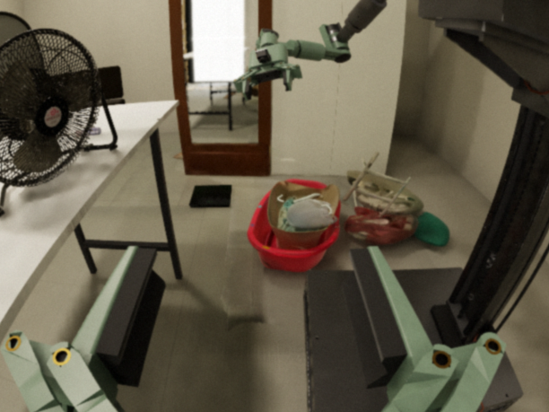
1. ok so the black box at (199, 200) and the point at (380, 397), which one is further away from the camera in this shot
the black box at (199, 200)
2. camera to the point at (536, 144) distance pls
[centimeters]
roughly 47.5 cm
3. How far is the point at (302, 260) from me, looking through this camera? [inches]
roughly 56.5 in
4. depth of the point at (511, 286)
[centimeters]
roughly 63.5 cm
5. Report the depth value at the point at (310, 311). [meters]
roughly 0.858 m
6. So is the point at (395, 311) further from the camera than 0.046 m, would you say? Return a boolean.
true
